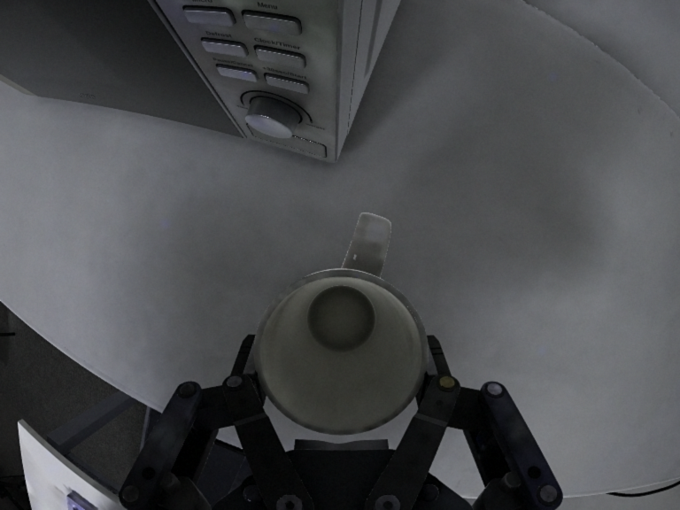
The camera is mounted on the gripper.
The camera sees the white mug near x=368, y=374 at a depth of 172 millimeters.
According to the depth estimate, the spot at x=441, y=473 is 255 millimeters from the camera.
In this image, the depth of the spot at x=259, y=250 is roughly 259 millimeters.
